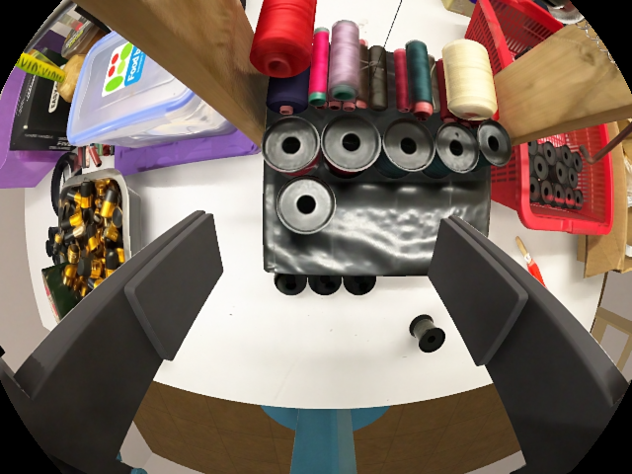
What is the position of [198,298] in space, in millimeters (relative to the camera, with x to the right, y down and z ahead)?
(-33, 18, 61)

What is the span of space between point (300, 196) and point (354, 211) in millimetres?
45

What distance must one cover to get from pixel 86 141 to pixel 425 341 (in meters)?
0.375

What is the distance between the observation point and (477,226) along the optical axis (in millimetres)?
152

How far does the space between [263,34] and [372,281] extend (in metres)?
0.203

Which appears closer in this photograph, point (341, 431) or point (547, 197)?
point (547, 197)

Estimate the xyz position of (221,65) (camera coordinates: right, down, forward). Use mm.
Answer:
(-38, -68, 73)

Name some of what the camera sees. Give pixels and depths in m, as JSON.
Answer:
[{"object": "thread spool", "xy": [379, 89], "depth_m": 0.131}, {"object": "metal tray", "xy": [131, 197], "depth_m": 0.209}]

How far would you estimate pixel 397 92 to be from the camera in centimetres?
13.6

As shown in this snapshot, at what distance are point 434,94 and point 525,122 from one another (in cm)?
6.6

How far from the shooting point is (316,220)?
4.94 inches

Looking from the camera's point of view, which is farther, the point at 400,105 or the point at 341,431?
the point at 341,431

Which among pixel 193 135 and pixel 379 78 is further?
pixel 193 135

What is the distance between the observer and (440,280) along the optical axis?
6.8 centimetres

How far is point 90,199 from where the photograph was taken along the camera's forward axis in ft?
0.623

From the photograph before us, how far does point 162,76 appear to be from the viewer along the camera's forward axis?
11.7 cm

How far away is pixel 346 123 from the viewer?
118mm

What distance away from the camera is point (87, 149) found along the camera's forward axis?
0.226 metres
